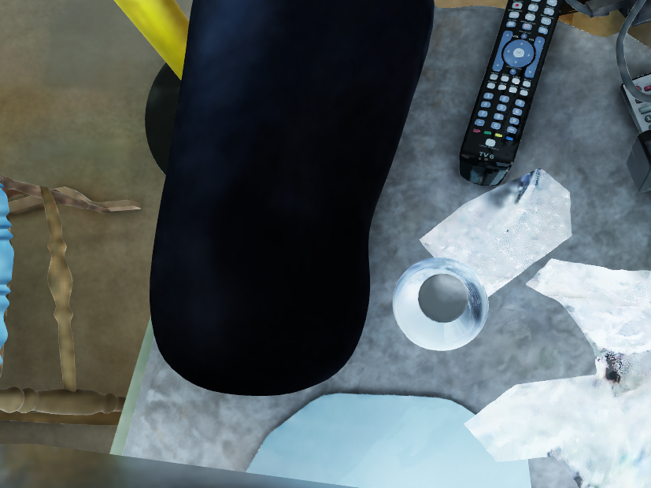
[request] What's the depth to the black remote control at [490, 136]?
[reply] About 0.552 meters
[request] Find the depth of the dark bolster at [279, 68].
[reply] About 0.446 meters
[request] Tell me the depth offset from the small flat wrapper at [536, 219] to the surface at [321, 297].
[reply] About -0.100 meters
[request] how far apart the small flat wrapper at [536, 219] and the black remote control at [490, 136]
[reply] About 0.084 meters
